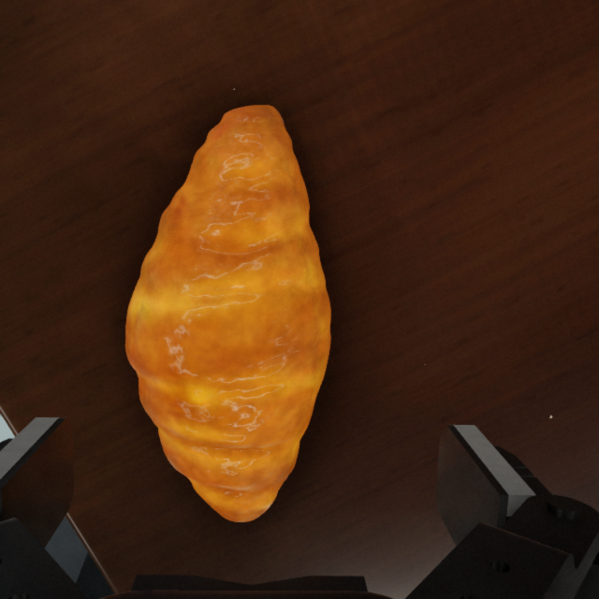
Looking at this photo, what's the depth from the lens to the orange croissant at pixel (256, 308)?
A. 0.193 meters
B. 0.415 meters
A. 0.193 meters
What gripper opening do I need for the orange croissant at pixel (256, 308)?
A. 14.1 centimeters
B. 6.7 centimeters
B. 6.7 centimeters
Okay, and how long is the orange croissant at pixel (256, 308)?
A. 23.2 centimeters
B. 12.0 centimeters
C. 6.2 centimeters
B. 12.0 centimeters
